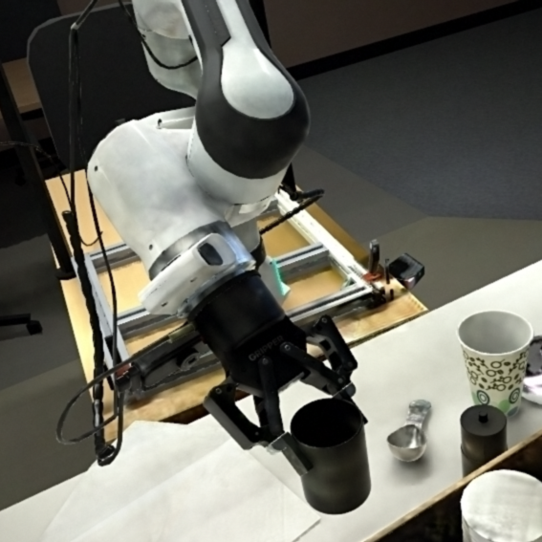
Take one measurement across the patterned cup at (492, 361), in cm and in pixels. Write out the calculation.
Real size ≈ 7.3 cm
Endpoints: (463, 355), (525, 368)
Apparent size = √((525 − 463)² + (368 − 355)²) = 63 px
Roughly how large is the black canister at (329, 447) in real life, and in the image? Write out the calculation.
Real size ≈ 10.2 cm
Endpoints: (323, 398), (339, 514)
Apparent size = √((339 − 323)² + (514 − 398)²) = 117 px
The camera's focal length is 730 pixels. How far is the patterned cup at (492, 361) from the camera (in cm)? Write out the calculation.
Distance = focal length × real size / apparent size = 730 × 7.3 / 63 = 84.6 cm
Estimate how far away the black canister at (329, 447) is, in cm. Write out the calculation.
Distance = focal length × real size / apparent size = 730 × 10.2 / 117 = 63.6 cm
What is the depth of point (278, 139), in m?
0.617
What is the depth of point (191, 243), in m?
0.636
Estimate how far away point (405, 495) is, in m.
0.815
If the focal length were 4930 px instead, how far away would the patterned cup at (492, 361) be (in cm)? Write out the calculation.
Distance = focal length × real size / apparent size = 4930 × 7.3 / 63 = 571.3 cm
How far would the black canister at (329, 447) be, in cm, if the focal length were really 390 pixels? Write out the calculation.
Distance = focal length × real size / apparent size = 390 × 10.2 / 117 = 34.0 cm
